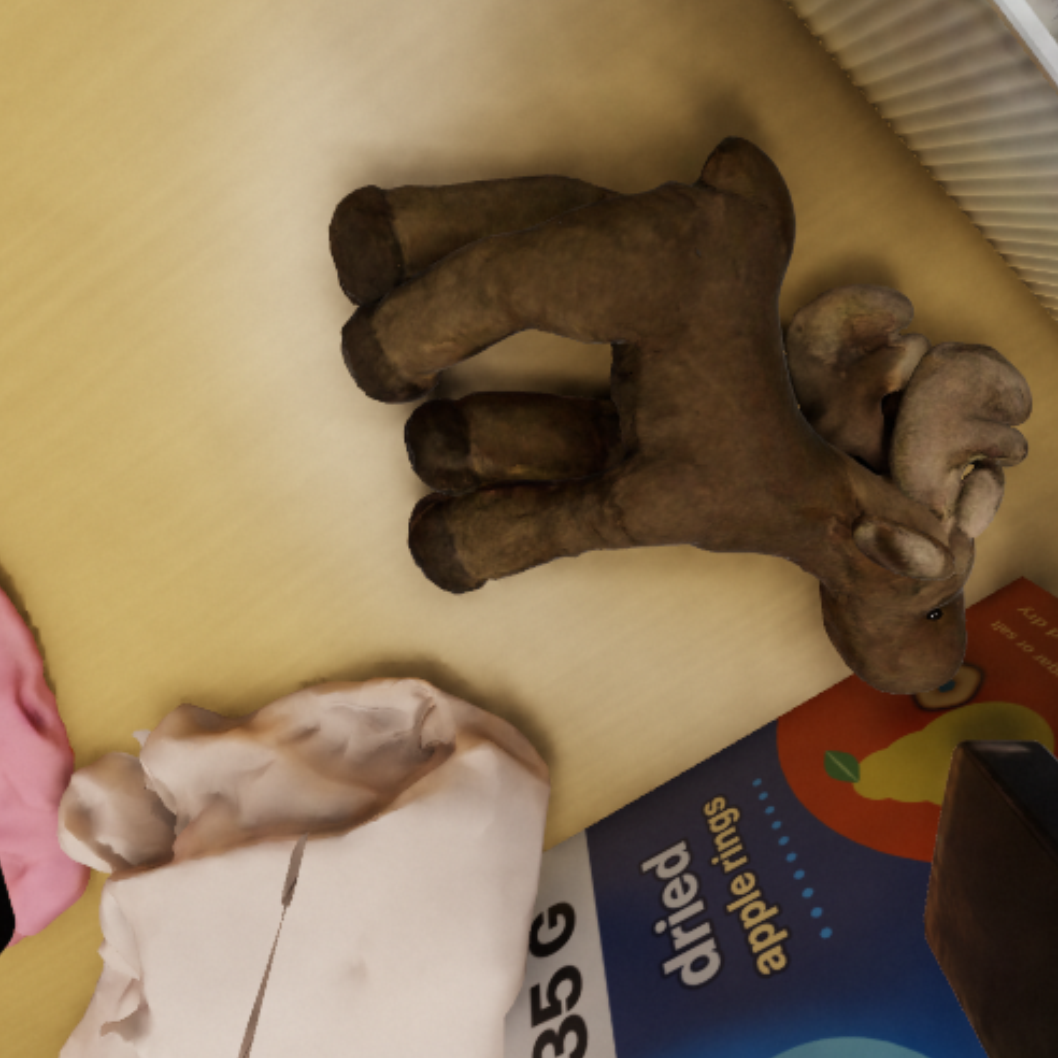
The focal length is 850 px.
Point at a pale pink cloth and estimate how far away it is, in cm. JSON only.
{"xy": [407, 867], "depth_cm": 27.3}
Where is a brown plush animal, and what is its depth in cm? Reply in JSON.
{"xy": [656, 261], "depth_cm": 21.4}
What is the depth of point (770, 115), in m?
0.253
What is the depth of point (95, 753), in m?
0.316
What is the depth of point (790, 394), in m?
0.243
